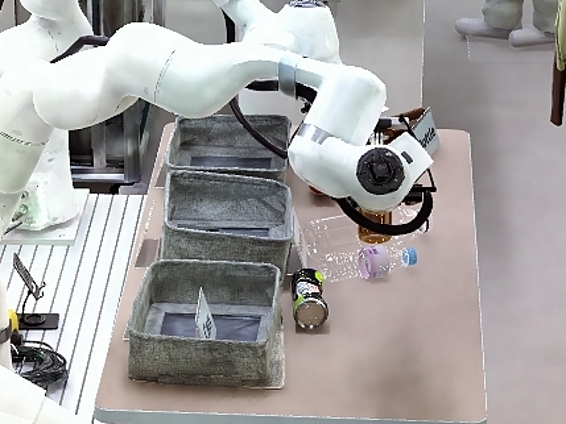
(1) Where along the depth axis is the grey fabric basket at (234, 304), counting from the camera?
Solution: About 397 cm.
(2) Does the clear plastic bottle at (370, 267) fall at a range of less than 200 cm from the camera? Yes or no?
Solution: No.
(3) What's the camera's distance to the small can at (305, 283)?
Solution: About 396 cm.
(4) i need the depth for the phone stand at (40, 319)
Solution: About 424 cm.
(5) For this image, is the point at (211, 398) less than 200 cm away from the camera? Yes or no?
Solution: No.
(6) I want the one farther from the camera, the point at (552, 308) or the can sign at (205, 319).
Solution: The point at (552, 308).
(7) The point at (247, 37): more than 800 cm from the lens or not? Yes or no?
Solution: No.
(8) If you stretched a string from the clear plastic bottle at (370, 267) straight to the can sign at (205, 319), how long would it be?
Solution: About 37 cm.
